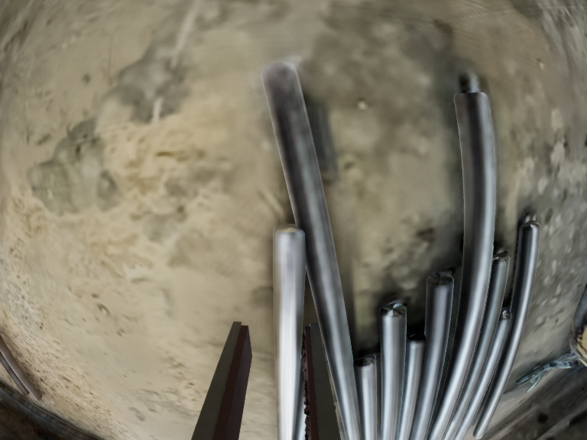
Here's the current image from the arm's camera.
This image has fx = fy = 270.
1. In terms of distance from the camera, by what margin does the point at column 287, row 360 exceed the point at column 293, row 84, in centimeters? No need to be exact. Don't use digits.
three centimetres
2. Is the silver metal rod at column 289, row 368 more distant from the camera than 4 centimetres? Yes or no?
yes
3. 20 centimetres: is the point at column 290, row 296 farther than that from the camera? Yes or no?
no
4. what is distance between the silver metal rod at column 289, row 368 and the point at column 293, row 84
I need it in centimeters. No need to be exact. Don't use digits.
twelve centimetres
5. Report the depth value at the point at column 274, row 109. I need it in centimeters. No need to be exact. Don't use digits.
eight centimetres
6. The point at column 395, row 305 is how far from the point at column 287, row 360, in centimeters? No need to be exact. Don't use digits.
five centimetres
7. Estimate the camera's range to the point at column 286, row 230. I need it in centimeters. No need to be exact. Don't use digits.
nine centimetres
